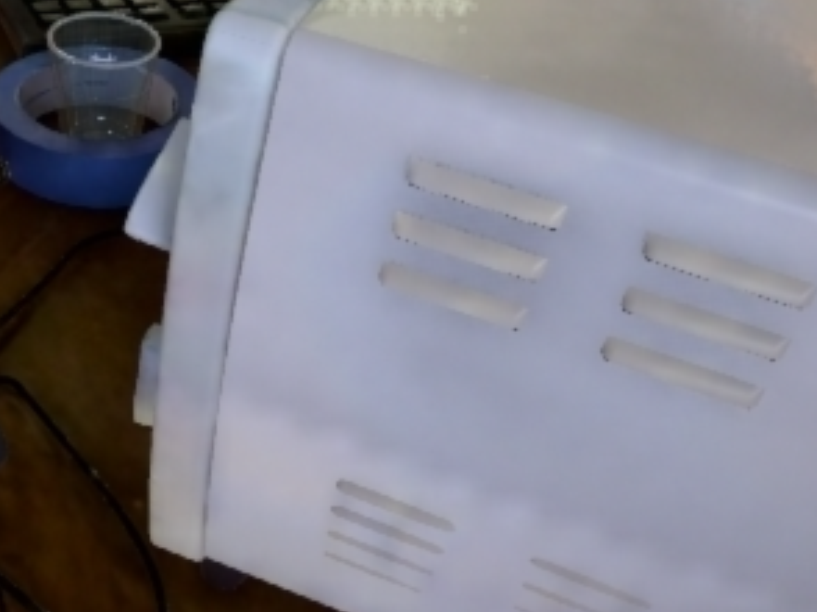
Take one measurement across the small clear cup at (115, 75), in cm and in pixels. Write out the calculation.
Actual size ≈ 4.6 cm
Opposite edges: (52, 75), (152, 75)
Apparent size = 152 − 52 = 100 px
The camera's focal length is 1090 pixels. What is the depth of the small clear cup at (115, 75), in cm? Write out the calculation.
Depth = focal length × actual size / apparent size = 1090 × 4.6 / 100 = 50.1 cm
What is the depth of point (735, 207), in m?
0.219
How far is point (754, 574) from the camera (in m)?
0.254
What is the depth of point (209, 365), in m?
0.279
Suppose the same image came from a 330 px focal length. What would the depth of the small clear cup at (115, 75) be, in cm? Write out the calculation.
Depth = focal length × actual size / apparent size = 330 × 4.6 / 100 = 15.2 cm
